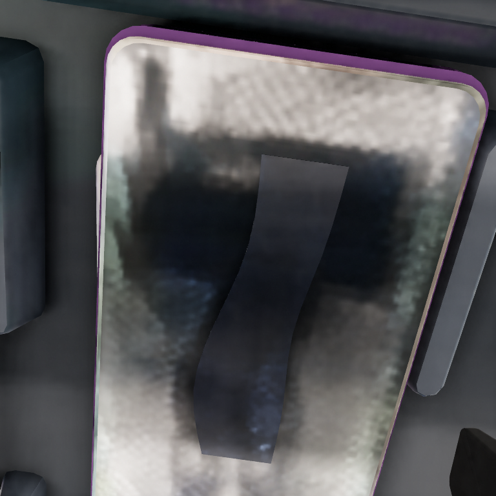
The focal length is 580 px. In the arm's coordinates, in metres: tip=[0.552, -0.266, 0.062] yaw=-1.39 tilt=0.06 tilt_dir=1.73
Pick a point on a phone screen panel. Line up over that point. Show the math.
Phone screen panel: at (301, 175)
Where the gripper would land: (234, 360)
Error right in the image ≈ 0.012 m
Error up in the image ≈ 0.046 m
Image right, in the arm's axes = (cos(yaw), sin(yaw)) = (cos(-1.39), sin(-1.39)) = (0.180, -0.984)
Image up, in the arm's axes = (-sin(yaw), cos(yaw)) = (0.984, 0.180)
Move = error right · image right + error up · image up = 0.012 · (0.180, -0.984) + 0.046 · (0.984, 0.180) = (0.047, -0.004) m
New position = tip + move = (0.552, -0.266) + (0.047, -0.004) = (0.599, -0.270) m
Distance to move = √(0.047² + (-0.004)²) = 0.047 m
Lined up before moving (within 0.02 m)? 0.047 ≥ 0.02, so no
